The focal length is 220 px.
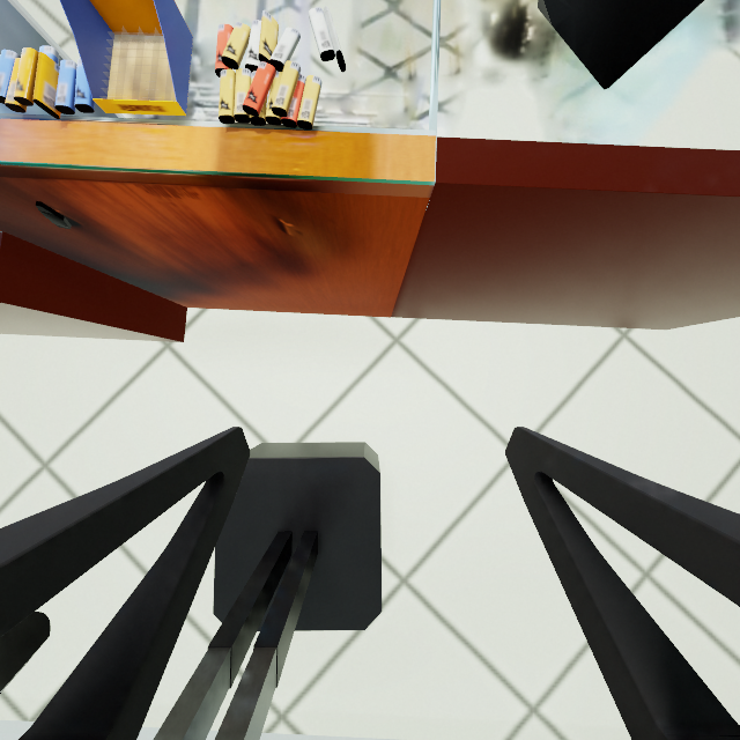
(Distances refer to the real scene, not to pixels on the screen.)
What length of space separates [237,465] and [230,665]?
28.35 inches

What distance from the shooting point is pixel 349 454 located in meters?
0.84

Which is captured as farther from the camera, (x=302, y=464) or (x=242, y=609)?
(x=302, y=464)

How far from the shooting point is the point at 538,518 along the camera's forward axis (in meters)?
0.07

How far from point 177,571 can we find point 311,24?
68.6 centimetres

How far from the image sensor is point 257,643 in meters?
0.45

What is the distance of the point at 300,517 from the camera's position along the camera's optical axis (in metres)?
0.80

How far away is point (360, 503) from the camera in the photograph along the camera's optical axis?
80.5 cm

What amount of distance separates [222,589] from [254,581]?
35.5 cm

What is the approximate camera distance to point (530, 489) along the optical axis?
0.07 m

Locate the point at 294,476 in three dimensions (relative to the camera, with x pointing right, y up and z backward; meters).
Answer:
(-0.280, -0.396, -0.810)

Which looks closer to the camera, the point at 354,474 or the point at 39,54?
the point at 39,54

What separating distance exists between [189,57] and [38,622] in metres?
0.93

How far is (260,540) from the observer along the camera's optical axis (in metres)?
0.80

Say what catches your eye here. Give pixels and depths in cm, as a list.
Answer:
- yellow lighter (24, 90): 33.8 cm

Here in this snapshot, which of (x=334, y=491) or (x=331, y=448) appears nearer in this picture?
(x=334, y=491)

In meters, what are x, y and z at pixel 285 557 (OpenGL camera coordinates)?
(-0.283, -0.627, -0.730)

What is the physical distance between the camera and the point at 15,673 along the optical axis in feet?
1.03
